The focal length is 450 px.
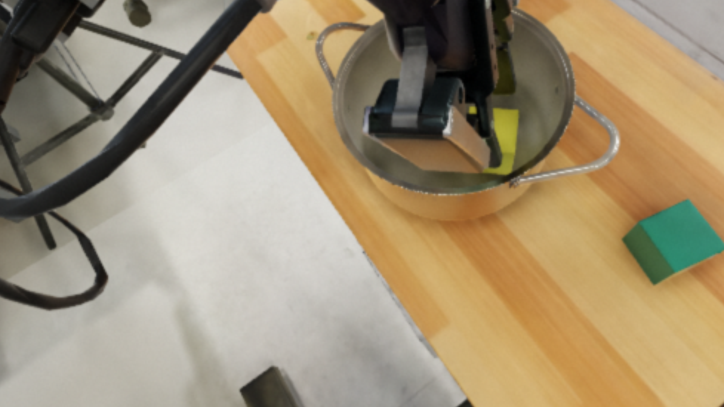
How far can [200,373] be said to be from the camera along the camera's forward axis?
865mm

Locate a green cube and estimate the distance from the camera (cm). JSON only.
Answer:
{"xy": [668, 249], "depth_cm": 21.3}

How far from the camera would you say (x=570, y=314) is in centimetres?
23.9

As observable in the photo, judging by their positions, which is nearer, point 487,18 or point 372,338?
point 487,18

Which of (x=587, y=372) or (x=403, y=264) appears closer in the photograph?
(x=587, y=372)

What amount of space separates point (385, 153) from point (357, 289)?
23.43 inches

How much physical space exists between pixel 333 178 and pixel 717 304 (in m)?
0.228

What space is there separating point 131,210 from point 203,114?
0.270m

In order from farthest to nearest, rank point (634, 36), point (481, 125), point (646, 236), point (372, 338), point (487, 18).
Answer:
point (372, 338)
point (634, 36)
point (646, 236)
point (481, 125)
point (487, 18)

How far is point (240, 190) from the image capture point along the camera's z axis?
100.1 centimetres

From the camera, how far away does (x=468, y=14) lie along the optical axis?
159 millimetres

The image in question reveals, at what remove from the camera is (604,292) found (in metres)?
0.240

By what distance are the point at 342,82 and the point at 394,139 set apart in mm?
113

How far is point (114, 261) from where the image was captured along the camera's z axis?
3.269 ft

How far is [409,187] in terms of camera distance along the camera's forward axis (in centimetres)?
22.0

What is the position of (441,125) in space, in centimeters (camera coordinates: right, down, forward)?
(2.6, -2.5, 14.2)

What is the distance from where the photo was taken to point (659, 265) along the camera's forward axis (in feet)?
0.720

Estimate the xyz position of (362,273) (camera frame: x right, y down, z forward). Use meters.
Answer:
(0.004, 0.131, 0.873)
